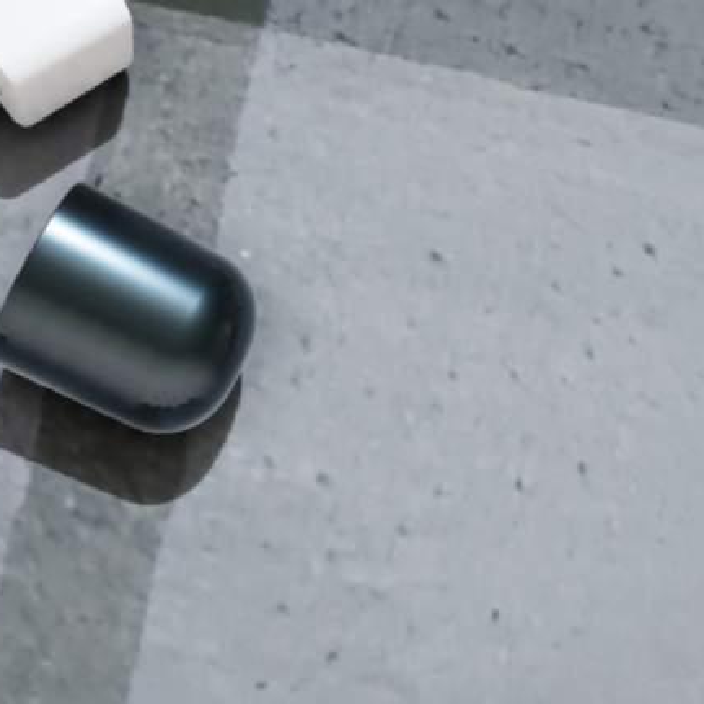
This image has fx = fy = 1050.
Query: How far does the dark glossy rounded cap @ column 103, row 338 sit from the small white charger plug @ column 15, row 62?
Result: 0.055 m
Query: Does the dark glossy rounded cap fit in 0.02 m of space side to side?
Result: No
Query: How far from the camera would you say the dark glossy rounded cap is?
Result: 0.181 m
